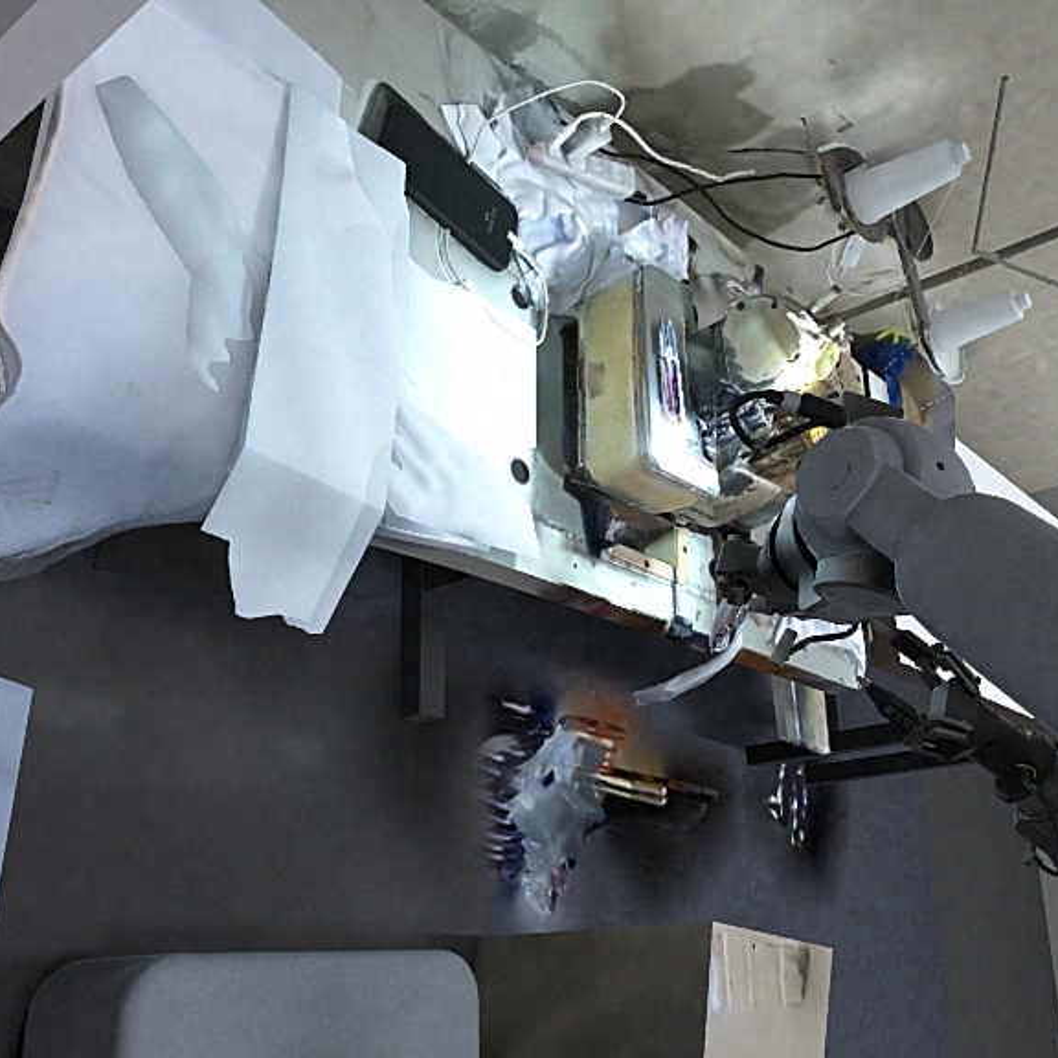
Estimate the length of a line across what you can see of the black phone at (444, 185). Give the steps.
Real size ≈ 16.5 cm
Opposite edges: (380, 126), (512, 249)
Size in the image = √((512 − 380)² + (249 − 126)²) = 180 px
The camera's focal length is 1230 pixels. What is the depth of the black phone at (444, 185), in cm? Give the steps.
Depth = focal length × real size / size in the image = 1230 × 16.5 / 180 = 112.8 cm
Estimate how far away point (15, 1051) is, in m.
1.31
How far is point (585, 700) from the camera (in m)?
2.18
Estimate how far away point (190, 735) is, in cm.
156.6
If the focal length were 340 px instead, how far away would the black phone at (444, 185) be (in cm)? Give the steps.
Depth = focal length × real size / size in the image = 340 × 16.5 / 180 = 31.2 cm
